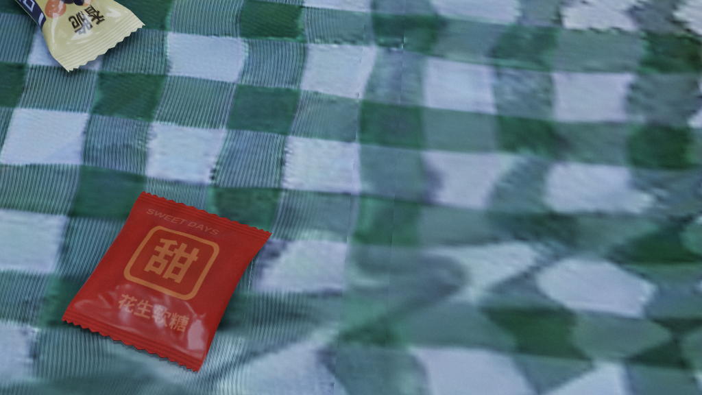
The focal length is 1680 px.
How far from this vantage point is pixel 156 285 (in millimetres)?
629

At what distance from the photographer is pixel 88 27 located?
2.345ft

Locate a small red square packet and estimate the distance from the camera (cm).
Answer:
(182, 265), 63.6 cm

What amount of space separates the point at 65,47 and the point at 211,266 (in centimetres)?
13.4

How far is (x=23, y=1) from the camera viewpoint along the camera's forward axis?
0.721m

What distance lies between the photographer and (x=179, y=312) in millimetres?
625

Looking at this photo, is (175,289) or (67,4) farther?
(67,4)

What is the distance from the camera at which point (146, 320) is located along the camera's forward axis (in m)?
0.624

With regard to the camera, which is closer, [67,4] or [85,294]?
[85,294]

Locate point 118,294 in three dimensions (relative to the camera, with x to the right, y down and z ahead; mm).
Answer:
(-87, 36, 627)

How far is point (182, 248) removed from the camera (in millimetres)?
641

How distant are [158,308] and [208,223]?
0.049m

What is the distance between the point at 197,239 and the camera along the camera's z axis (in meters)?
0.645

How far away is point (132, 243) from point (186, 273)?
0.026m

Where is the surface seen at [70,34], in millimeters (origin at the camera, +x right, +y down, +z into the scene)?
(-119, -69, 713)

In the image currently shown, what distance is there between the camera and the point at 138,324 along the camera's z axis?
2.048 feet
